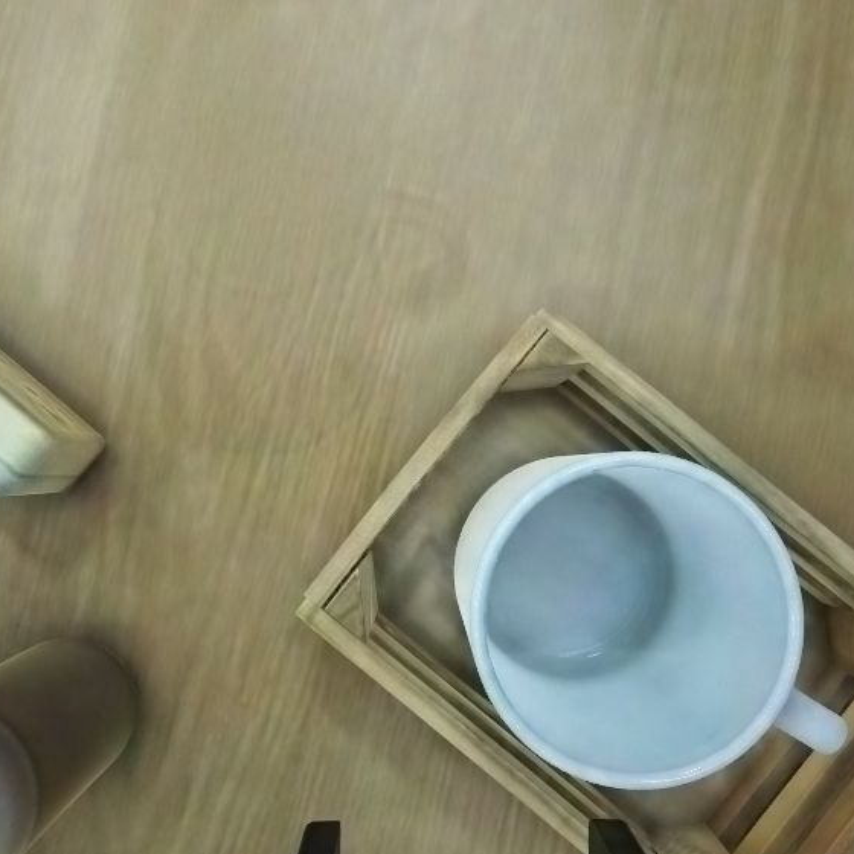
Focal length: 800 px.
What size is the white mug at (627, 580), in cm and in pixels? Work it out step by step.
True size ≈ 7.8 cm
Opposite edges: (590, 454), (687, 783)
Size in the image = √((687 - 590)² + (783 - 454)²) = 343 px
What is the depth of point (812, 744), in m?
0.200
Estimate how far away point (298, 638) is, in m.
0.280
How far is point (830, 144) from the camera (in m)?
0.286
